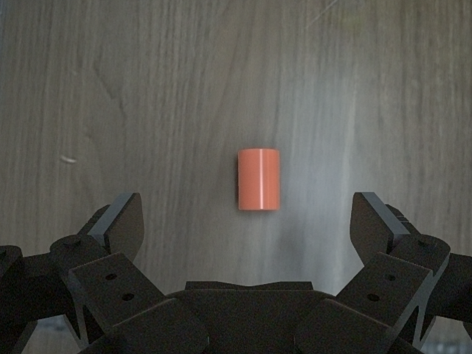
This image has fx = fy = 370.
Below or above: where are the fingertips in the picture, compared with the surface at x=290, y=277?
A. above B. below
A
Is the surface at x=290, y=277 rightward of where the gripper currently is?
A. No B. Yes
B
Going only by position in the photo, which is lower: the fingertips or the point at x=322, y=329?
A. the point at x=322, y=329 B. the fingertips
A
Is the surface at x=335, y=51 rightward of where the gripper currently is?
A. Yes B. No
A
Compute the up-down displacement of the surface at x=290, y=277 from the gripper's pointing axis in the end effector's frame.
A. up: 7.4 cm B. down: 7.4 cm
B
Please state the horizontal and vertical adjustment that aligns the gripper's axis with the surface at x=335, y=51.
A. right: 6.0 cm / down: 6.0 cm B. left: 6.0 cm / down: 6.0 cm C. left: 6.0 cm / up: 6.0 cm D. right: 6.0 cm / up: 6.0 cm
D
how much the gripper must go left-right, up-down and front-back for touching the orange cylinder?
right: 0.9 cm / up: 0.1 cm / forward: 6.4 cm
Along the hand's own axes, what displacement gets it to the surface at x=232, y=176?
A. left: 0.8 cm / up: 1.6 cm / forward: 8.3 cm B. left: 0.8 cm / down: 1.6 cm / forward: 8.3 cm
B
